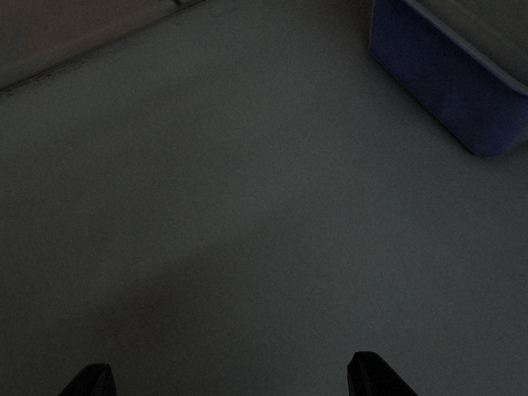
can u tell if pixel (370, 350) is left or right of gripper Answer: right
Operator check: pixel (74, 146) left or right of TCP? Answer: left
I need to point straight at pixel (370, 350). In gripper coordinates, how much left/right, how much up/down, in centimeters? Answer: 7 cm to the right and 9 cm down
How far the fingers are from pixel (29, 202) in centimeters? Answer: 24 cm
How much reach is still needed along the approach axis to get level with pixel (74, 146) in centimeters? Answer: 22 cm
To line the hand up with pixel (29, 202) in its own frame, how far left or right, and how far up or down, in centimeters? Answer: 15 cm to the left and 4 cm down
